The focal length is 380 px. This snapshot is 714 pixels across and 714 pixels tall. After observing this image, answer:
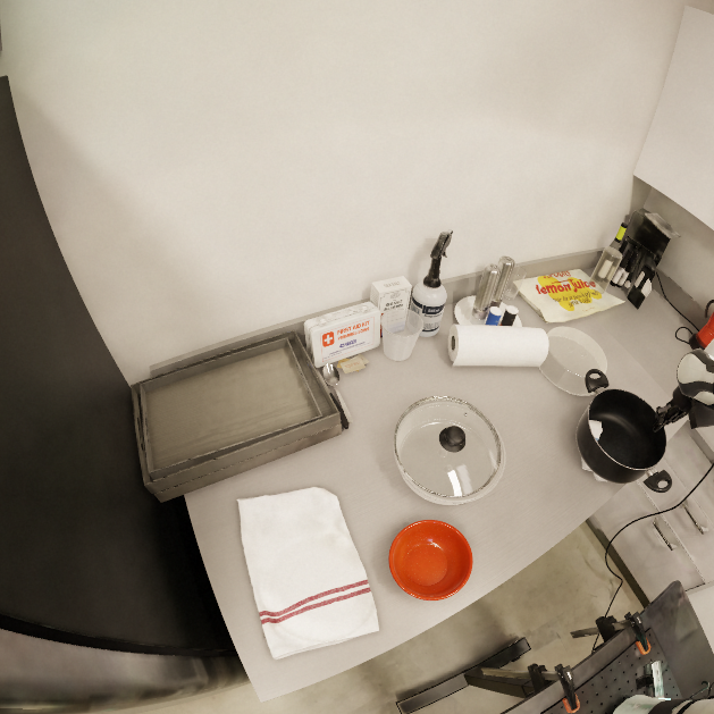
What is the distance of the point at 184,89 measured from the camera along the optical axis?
50.6 cm

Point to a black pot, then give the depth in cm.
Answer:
(635,436), 85.7 cm

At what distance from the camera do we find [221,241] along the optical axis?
29.94 inches

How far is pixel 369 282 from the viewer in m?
1.042

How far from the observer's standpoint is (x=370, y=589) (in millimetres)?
646

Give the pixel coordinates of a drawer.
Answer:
(696,543)

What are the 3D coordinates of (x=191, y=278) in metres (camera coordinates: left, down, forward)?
(0.366, -0.176, 0.785)

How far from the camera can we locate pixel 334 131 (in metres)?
0.693

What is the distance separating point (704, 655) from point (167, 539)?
4.130 feet

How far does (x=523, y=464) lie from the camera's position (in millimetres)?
843

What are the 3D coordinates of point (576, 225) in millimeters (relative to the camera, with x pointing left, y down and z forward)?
(-845, -529, 1270)

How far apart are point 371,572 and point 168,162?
0.873 metres

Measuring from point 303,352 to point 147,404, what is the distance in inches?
16.70

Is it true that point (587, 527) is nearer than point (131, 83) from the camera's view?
No

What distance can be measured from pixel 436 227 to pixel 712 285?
1369 millimetres

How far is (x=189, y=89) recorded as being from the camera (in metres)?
0.510

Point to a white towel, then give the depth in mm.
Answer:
(295, 568), 667 mm

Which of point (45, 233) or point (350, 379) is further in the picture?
point (350, 379)

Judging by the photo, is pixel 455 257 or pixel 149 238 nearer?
pixel 149 238

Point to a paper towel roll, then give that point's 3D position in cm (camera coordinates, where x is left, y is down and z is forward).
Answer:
(502, 339), at (-39.5, -5.0, 99.4)

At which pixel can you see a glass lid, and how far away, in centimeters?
[455,446], 76.8 centimeters

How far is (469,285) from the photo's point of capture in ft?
3.990

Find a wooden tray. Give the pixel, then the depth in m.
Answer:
[316,381], 0.933 m
